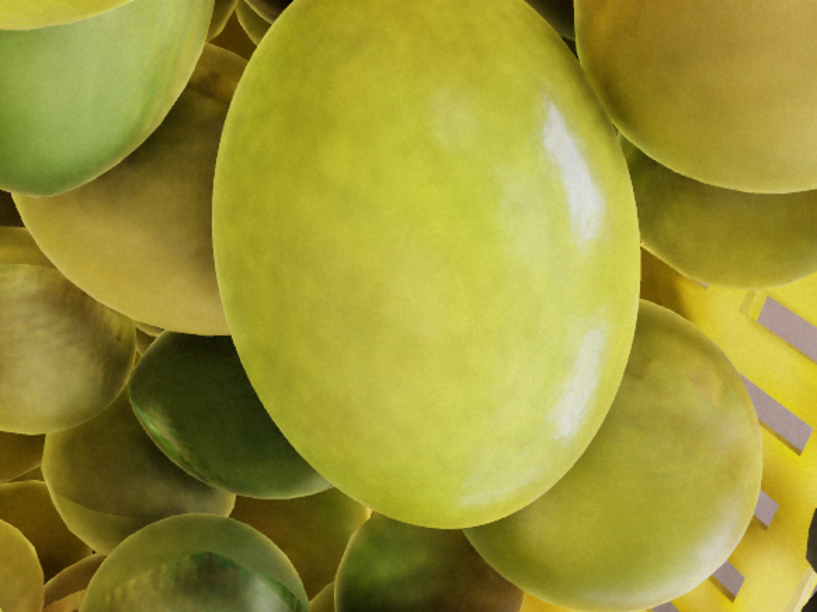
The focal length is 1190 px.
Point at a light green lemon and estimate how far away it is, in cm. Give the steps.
Pixel: (490, 292)
Endpoints: (211, 235), (640, 235)
Apparent size = 640 - 211 = 429 px
Physical size ≈ 5.7 cm
Distance from the camera = focal length × physical size / apparent size = 1190 × 5.7 / 429 = 15.8 cm
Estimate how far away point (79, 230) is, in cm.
18.9
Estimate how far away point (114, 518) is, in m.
0.232
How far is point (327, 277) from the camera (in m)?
0.146
